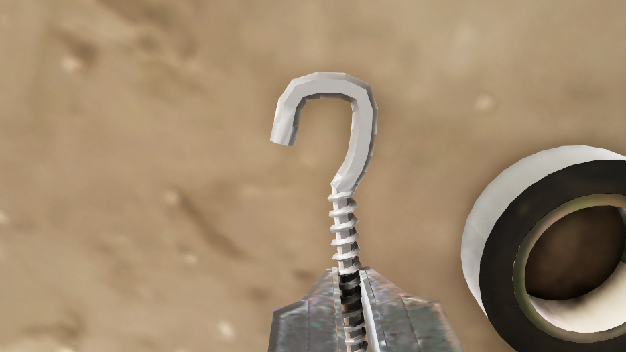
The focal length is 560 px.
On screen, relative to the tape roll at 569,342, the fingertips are higher.
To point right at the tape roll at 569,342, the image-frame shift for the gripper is down.
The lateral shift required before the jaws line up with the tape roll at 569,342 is 6.0 centimeters right.
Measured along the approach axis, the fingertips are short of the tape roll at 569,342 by 0.7 centimeters.
